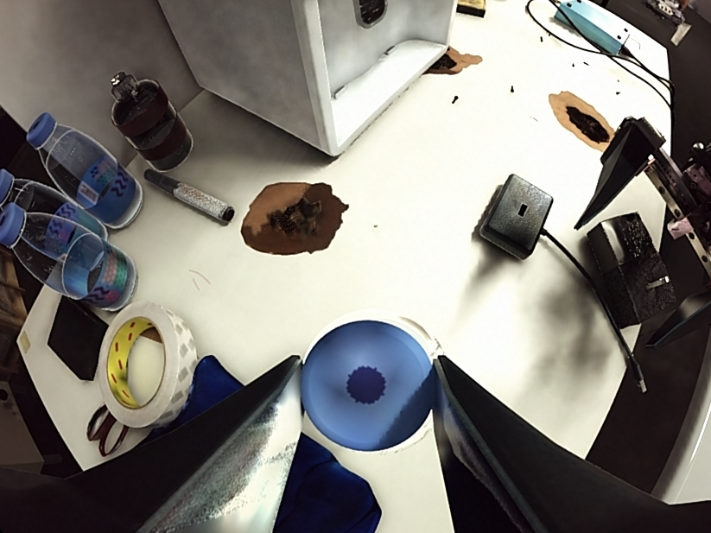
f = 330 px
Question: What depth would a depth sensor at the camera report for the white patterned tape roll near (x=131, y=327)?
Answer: 26.2 centimetres

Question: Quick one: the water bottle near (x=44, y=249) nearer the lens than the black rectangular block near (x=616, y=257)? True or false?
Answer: true

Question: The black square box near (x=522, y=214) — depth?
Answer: 27.5 centimetres

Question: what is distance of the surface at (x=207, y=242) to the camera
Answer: 30.2 centimetres

